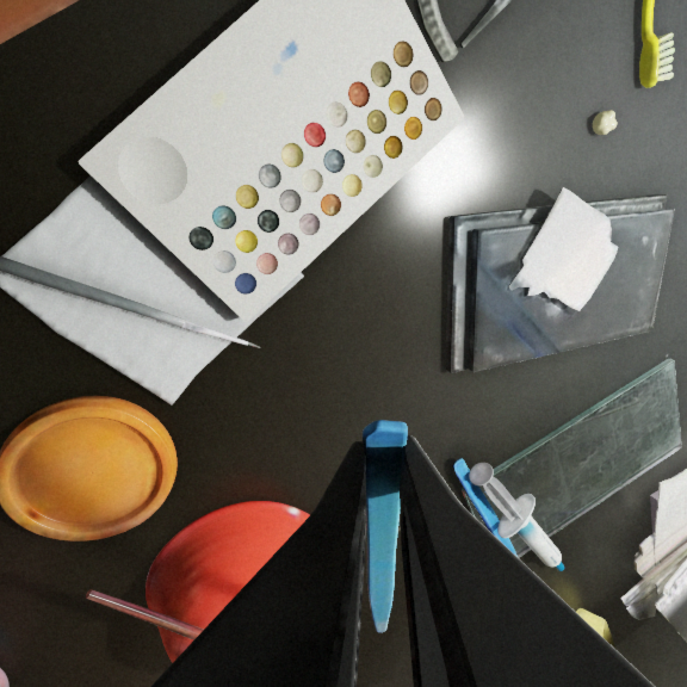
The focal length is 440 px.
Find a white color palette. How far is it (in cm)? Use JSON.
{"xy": [203, 171], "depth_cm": 18.9}
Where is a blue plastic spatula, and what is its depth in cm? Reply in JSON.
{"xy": [379, 564], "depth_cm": 14.3}
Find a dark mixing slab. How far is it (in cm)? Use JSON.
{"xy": [503, 248], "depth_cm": 25.0}
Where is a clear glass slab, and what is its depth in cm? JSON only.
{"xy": [602, 447], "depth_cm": 35.7}
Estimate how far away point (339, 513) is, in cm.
7.6
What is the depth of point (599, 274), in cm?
26.8
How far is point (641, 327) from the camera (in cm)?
31.1
